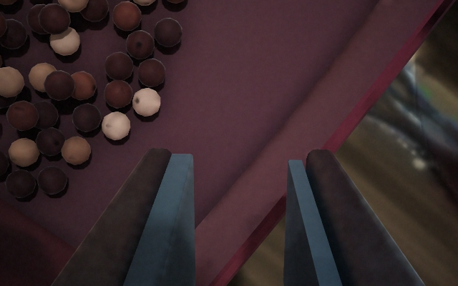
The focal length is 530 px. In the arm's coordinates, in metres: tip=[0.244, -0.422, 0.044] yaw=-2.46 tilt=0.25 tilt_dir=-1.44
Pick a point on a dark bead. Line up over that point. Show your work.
Dark bead: at (86, 118)
Where the gripper would land: (204, 157)
Gap right in the picture ≈ -0.033 m
Gap up in the picture ≈ 0.012 m
Picture right, in the arm's axes = (cos(yaw), sin(yaw)) = (cos(-2.46), sin(-2.46)) = (-0.777, -0.630)
Picture up, in the arm's axes = (-sin(yaw), cos(yaw)) = (0.630, -0.777)
Move = gap right × picture right + gap up × picture up = -0.033 × (-0.777, -0.630) + 0.012 × (0.630, -0.777) = (0.033, 0.011) m
Goal = tip + move = (0.244, -0.422) + (0.033, 0.011) = (0.277, -0.411) m
Length of the move = √(0.033² + 0.011²) = 0.035 m
Lined up before the move (within 0.02 m)? 0.035 ≥ 0.02, so no
